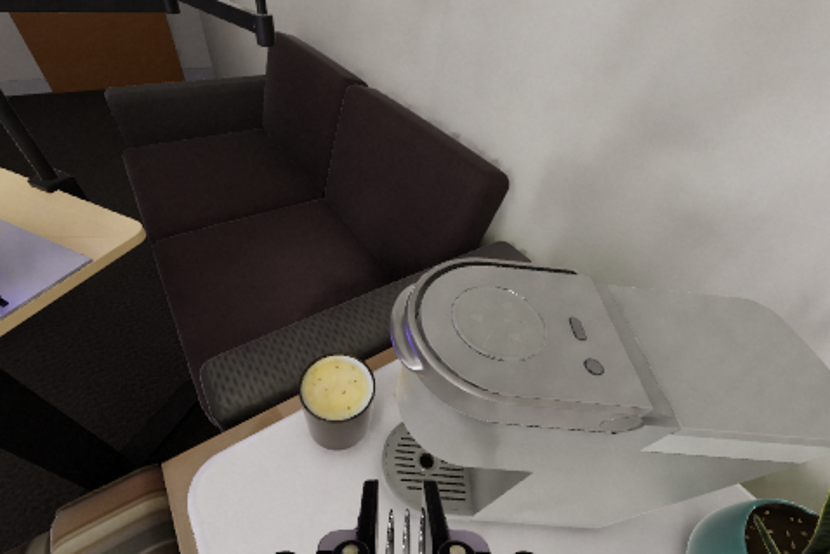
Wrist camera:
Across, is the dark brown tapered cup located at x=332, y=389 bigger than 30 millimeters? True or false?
true
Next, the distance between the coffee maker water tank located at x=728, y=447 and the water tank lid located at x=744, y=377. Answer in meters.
The straight-line distance between the coffee maker water tank located at x=728, y=447 and the water tank lid located at x=744, y=377 is 0.045 meters.
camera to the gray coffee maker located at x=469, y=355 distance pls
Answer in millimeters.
The camera sees the gray coffee maker located at x=469, y=355 at a depth of 199 millimeters.
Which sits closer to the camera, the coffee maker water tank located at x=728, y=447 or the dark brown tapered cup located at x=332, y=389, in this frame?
In the comparison between the coffee maker water tank located at x=728, y=447 and the dark brown tapered cup located at x=332, y=389, the closer to the camera is the coffee maker water tank.
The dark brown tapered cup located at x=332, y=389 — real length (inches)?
Along its longest axis, the dark brown tapered cup located at x=332, y=389 measures 4.7 inches.
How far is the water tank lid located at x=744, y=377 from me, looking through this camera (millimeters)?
The water tank lid located at x=744, y=377 lies at roughly 220 millimeters from the camera.
